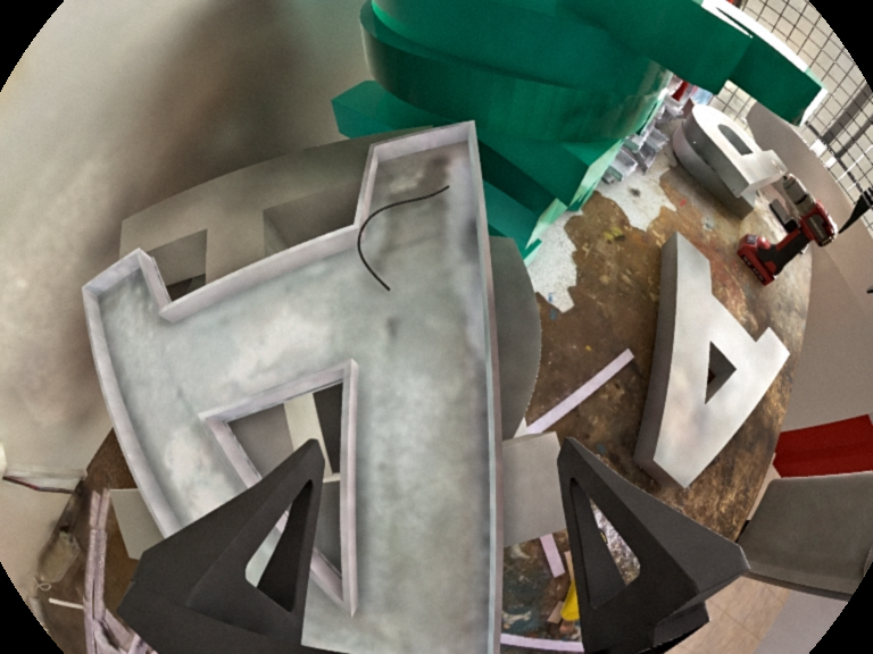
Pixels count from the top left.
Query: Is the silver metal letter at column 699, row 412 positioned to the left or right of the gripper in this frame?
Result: right
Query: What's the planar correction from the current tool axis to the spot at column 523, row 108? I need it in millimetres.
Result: 60mm to the right; 134mm up
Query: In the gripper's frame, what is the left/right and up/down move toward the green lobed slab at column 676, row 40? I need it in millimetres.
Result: 128mm to the right; 182mm up
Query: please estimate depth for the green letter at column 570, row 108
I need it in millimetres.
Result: 195mm
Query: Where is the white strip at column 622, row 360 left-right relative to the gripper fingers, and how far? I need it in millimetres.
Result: 257mm to the right
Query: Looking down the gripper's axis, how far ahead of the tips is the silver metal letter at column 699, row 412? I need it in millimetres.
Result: 174mm
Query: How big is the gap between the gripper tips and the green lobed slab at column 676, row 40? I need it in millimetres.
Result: 239mm
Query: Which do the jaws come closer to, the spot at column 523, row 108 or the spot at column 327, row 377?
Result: the spot at column 327, row 377
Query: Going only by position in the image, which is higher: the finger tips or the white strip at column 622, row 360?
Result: the white strip at column 622, row 360
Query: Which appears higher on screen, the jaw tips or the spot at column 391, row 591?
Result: the jaw tips
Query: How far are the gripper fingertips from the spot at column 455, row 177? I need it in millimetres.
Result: 163mm
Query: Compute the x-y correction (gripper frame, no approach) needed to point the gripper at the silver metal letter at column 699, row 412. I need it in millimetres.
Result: 352mm to the right; 176mm down
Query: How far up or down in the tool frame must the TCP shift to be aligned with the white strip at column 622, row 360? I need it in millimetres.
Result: 151mm down
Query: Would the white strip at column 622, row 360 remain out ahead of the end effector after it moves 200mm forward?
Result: yes
